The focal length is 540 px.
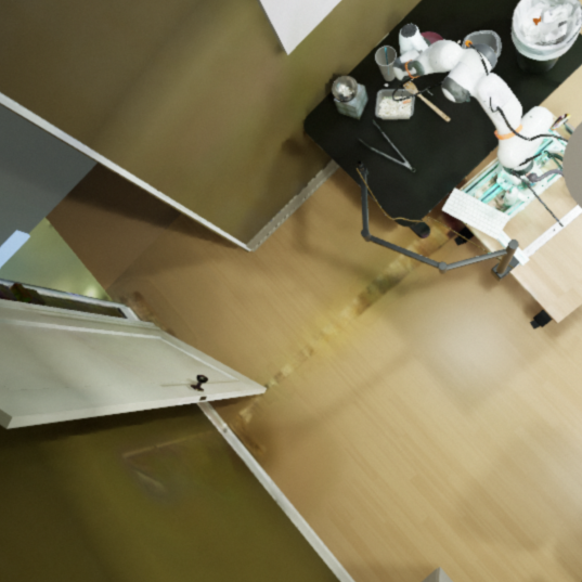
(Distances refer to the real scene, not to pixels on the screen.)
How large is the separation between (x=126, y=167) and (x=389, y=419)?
1.968 m

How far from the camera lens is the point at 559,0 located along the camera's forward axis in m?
2.245

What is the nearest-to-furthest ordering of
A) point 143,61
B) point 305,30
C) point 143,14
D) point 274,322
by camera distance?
point 143,14, point 143,61, point 305,30, point 274,322

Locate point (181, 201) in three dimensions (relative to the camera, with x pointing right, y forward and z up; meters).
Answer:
(-0.511, 2.605, 0.420)

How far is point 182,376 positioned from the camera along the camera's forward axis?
2703 mm

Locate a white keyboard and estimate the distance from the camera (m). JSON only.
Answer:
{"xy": [478, 218], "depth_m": 2.354}

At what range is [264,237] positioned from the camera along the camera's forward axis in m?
3.478

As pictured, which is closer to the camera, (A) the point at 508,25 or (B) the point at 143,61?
(B) the point at 143,61

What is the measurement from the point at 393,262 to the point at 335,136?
89.3 cm

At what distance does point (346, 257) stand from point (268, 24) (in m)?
1.512

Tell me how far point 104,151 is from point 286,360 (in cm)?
171.9

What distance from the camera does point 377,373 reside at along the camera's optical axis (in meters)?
3.162

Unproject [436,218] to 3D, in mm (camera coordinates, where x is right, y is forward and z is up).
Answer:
(877, 3200, 436)

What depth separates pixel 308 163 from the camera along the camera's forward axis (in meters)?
3.165

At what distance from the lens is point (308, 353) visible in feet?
10.833

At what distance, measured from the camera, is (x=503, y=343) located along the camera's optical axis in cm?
298.2

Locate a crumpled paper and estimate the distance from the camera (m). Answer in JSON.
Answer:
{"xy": [557, 17], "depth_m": 2.253}

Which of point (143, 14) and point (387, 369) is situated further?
point (387, 369)

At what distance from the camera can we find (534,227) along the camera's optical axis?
2318 millimetres
